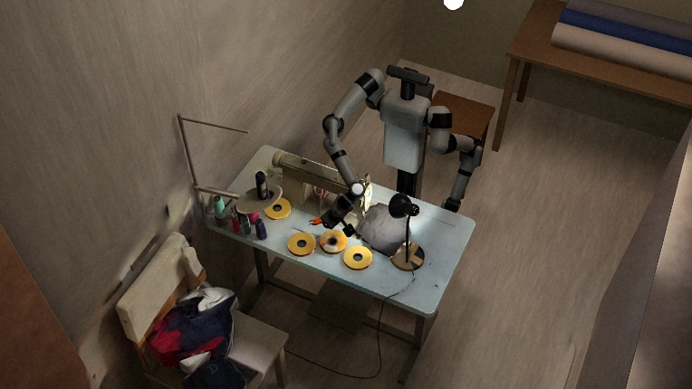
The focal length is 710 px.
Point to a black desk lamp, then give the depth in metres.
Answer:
(414, 252), 3.027 metres

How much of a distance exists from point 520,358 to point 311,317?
1088 mm

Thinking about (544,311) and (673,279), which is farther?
(544,311)

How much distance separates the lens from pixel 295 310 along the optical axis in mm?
3777

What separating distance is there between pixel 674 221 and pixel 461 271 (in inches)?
64.89

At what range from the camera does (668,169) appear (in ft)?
9.603

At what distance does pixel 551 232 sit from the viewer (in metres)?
4.114

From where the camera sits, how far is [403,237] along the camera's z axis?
307.9cm

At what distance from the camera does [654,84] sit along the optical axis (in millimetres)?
3754

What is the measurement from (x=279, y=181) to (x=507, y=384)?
1.497 m

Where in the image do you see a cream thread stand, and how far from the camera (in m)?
(252, 206), 2.908 m

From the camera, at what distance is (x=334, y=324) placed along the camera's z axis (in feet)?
11.886

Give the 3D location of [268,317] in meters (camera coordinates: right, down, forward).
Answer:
(-0.407, 0.646, 3.753)

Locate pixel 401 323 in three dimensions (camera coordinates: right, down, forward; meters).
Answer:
(0.291, 0.674, 3.725)

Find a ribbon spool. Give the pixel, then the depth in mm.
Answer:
(366, 257), 3015 mm

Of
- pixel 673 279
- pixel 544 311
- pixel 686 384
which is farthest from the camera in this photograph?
pixel 544 311

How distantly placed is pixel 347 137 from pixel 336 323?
4.713 feet

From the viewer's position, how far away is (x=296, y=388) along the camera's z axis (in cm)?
349.0

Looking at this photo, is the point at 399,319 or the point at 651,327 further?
the point at 399,319

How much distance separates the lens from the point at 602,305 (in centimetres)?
361.7
